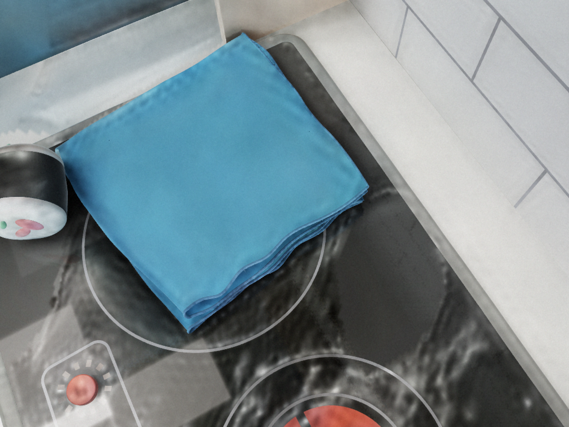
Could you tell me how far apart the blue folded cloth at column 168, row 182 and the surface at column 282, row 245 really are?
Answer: About 59 mm.
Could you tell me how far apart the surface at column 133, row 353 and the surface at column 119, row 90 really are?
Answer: About 135 mm.
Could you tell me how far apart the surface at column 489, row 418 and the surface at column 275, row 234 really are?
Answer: About 108 mm.
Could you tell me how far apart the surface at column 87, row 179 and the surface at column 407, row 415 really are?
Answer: About 168 mm.
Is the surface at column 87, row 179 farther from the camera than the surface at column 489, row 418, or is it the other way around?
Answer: The surface at column 87, row 179.
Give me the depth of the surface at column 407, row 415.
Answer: About 207 mm.
